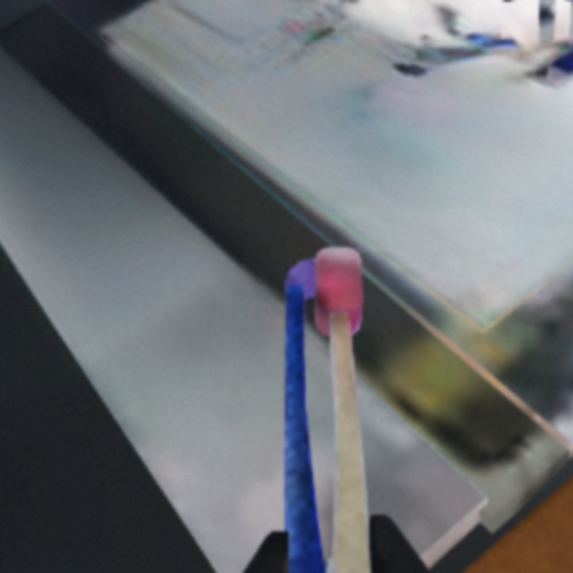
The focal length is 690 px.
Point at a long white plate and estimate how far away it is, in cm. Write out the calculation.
Location: (138, 255)
Edges: (62, 338), (209, 241)
Size in the image = sqrt((209 - 62)^2 + (338 - 241)^2) = 176 px
Physical size: about 7.6 cm
Depth = focal length * physical size / size in the image = 690 * 7.6 / 176 = 29.8 cm
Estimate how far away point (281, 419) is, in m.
0.247
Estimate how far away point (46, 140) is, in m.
0.387
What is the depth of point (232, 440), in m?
0.248
